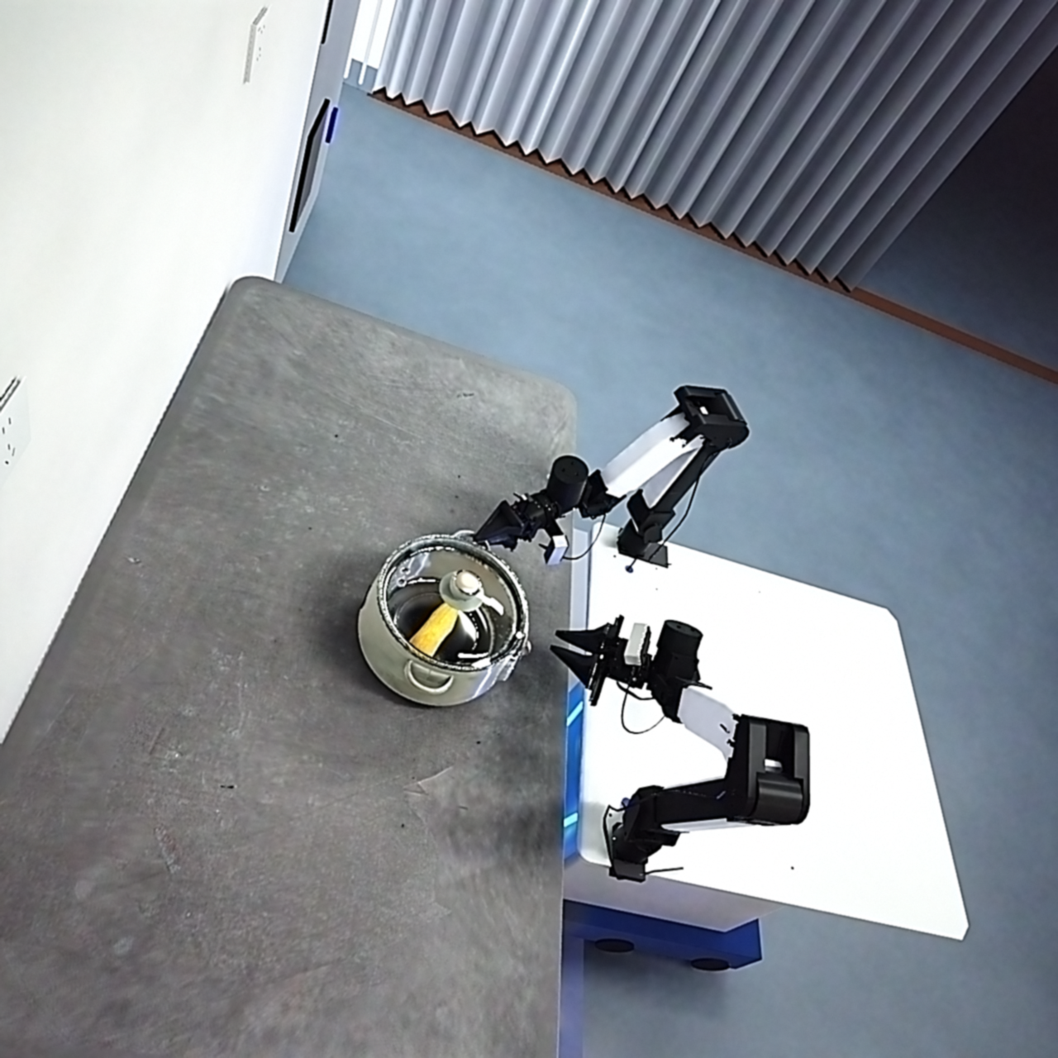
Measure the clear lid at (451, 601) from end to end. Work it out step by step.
Physical span ≈ 23.5 cm
Edge pixels: (383, 567), (523, 637)
Span in pixels = sqrt((523 - 383)^2 + (637 - 567)^2) = 157 px
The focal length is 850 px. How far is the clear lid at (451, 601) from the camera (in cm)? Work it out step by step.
Depth = focal length * physical span / span in pixels = 850 * 23.5 / 157 = 127.2 cm
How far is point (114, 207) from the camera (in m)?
0.879
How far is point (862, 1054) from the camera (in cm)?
205.6
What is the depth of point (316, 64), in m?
2.067
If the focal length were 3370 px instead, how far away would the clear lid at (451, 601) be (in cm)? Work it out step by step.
Depth = focal length * physical span / span in pixels = 3370 * 23.5 / 157 = 504.4 cm
